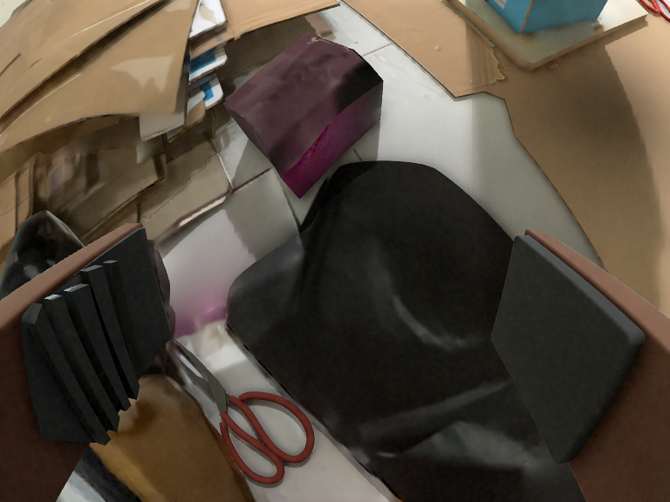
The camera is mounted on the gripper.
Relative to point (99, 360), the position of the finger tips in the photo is higher.
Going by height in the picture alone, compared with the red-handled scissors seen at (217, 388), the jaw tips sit higher.
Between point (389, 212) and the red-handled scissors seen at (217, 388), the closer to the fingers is point (389, 212).
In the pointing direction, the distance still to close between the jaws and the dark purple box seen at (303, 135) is 0.27 m.
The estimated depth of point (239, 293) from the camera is 0.35 m.
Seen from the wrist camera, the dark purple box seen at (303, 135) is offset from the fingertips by 0.04 m left.
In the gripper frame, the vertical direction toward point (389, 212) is down.
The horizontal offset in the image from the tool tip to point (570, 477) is 0.25 m right.
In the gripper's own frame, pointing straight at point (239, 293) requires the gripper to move down.
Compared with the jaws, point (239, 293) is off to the left.
